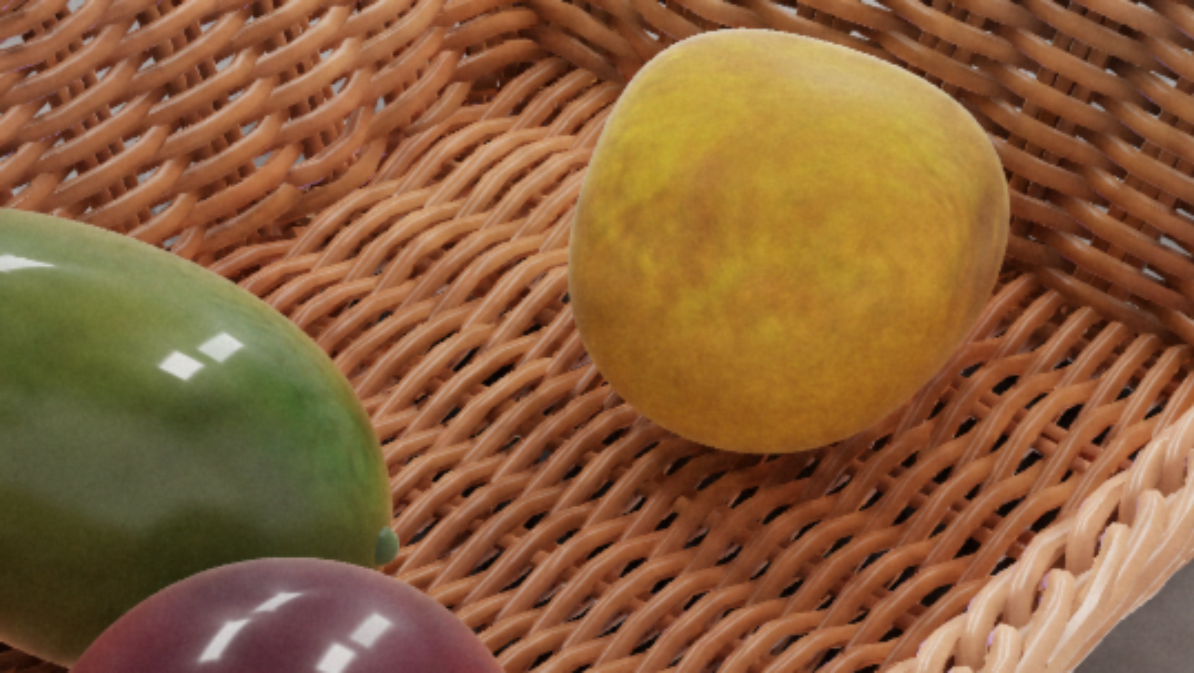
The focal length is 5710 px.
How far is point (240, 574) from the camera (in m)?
0.652
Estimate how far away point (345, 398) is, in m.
0.715
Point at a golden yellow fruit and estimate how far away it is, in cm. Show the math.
Pixel: (844, 276)
Edge pixels: (584, 182), (980, 314)
Apparent size = sqrt((980 - 584)**2 + (314 - 182)**2) = 417 px
True size ~ 5.6 cm
Distance = focal length * true size / apparent size = 5710 * 5.6 / 417 = 76.7 cm
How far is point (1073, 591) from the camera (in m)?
0.677
